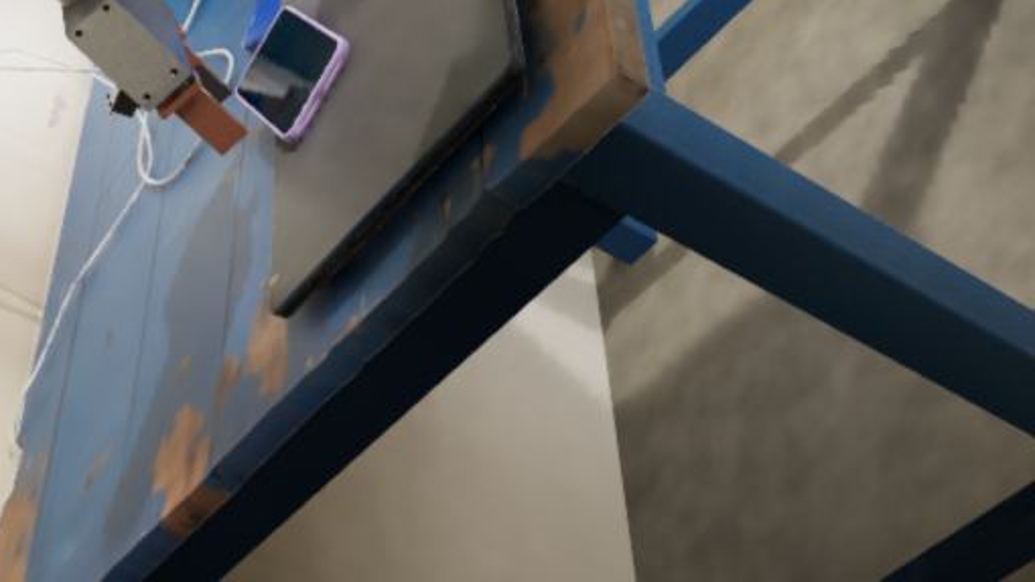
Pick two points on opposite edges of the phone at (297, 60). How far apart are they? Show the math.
Real size ≈ 8.2 cm
Endpoints: (263, 121), (318, 24)
Apparent size = √((318 − 263)² + (121 − 24)²) = 112 px
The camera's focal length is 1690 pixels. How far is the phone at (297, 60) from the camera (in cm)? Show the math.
Depth = focal length × real size ÷ apparent size = 1690 × 8.2 ÷ 112 = 123.7 cm
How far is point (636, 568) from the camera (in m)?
1.92
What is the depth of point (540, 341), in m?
2.11
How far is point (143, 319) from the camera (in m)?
1.36
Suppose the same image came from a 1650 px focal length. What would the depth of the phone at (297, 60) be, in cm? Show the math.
Depth = focal length × real size ÷ apparent size = 1650 × 8.2 ÷ 112 = 120.8 cm
